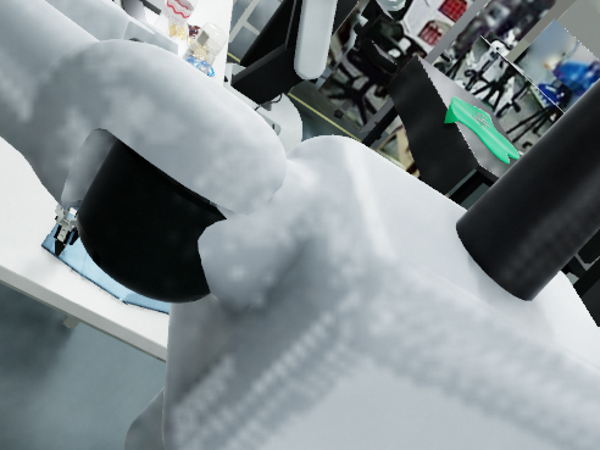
### Taking depth into account, what's the distance between the water bottle @ <173, 10> and the spot at <292, 368>?
[A] 85.4 centimetres
[B] 56.9 centimetres
[C] 128.1 centimetres
[D] 192.3 centimetres
C

### For this photo, is the spot at <351, 284> or the spot at <99, 428> closer to the camera?
[A] the spot at <99, 428>
[B] the spot at <351, 284>
B

### So which is further, the water bottle @ <173, 10> or the spot at <593, 161>?
[A] the spot at <593, 161>
[B] the water bottle @ <173, 10>
B

### Which is closest to the camera between the spot at <190, 384> and the spot at <223, 61>?
[A] the spot at <223, 61>
[B] the spot at <190, 384>
B

